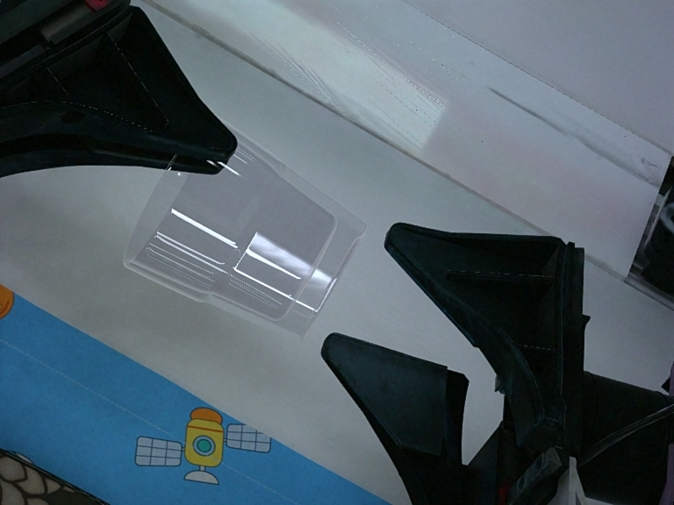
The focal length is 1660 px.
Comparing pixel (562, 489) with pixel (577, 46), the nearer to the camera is pixel (562, 489).
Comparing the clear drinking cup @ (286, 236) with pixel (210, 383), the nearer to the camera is the clear drinking cup @ (286, 236).
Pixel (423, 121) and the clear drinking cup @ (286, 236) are 36.7 cm apart.
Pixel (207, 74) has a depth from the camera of 106.0 cm.
